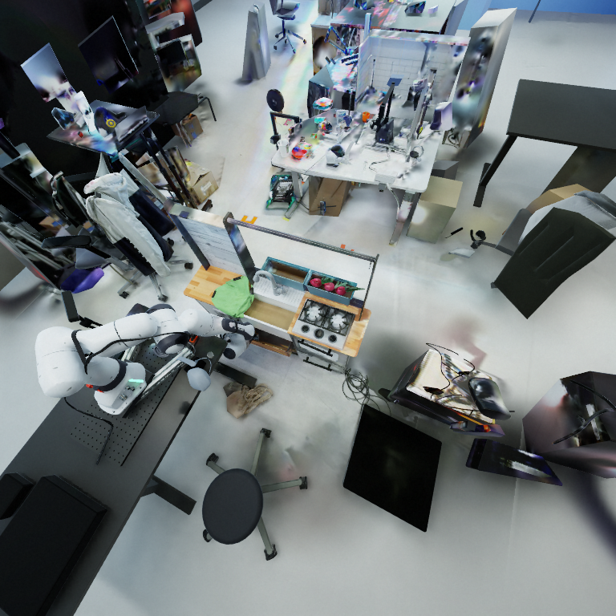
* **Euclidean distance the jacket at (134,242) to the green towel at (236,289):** 0.8 m
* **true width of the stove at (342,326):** 0.3 m
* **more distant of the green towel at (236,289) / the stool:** the green towel
